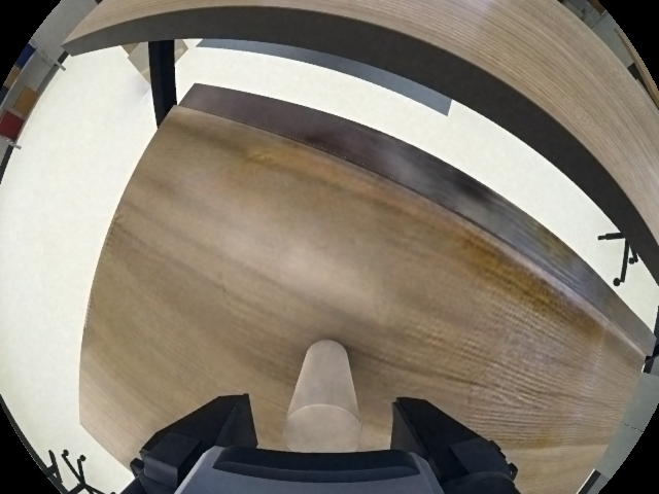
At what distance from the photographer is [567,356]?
0.516ft

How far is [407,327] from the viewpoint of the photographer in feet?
0.538

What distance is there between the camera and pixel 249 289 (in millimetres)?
167

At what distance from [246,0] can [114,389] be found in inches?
11.98

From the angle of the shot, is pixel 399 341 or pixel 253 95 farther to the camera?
pixel 253 95

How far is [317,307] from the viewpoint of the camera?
0.544 feet

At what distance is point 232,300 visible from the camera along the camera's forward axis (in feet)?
0.546

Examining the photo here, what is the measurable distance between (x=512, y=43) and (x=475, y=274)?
0.525 ft

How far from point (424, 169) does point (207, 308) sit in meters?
0.191

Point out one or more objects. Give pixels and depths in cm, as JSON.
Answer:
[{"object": "thick cylinder", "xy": [330, 388], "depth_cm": 8.7}]

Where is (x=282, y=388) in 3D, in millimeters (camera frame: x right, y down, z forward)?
(-34, 102, 159)

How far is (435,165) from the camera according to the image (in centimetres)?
17.3

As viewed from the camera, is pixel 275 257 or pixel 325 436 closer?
pixel 325 436

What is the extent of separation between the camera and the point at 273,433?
0.506 feet

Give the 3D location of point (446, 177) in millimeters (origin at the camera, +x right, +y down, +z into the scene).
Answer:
(89, -53, 172)

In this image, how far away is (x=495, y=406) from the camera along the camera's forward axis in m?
0.154

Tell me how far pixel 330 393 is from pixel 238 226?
0.131 meters
